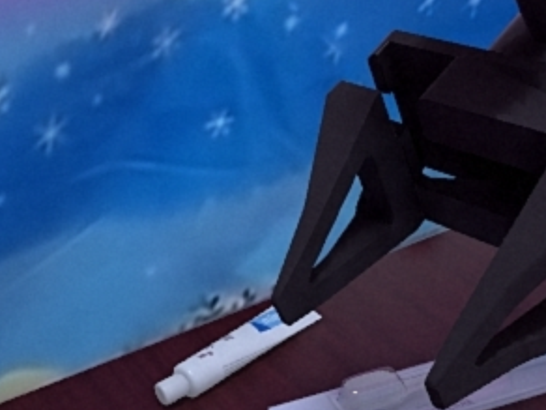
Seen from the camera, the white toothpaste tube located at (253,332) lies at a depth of 489 millimeters.
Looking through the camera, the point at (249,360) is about 478 millimeters away.
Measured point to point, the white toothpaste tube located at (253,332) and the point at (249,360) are 17 millimeters apart.
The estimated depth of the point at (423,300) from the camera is 528 millimeters.
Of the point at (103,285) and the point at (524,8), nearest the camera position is the point at (524,8).
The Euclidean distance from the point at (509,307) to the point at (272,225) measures 257 millimeters.
